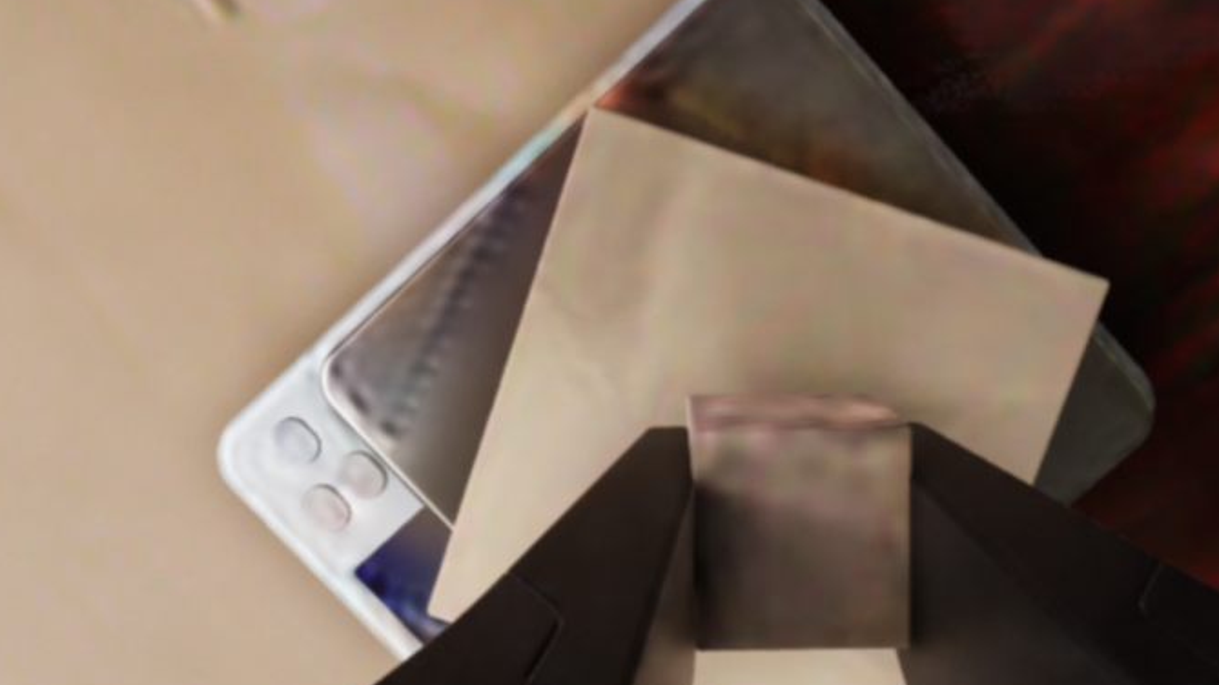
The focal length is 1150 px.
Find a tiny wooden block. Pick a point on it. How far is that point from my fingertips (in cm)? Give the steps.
Where the fingertips would meet: at (763, 476), depth ≈ 11.1 cm
Tiny wooden block: at (820, 467), depth ≈ 9.4 cm
Forward = object depth - fingertip depth = 9.4 - 11.1 = -1.7 cm
Right of the fingertips ≈ 0.3 cm
Down from the fingertips ≈ -0.3 cm
Total distance = √(forward² + right² + down²) = √((-1.7)² + 0.3² + (-0.3)²) = 1.8 cm
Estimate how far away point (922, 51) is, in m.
0.204
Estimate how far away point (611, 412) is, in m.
0.125
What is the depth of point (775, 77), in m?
0.179
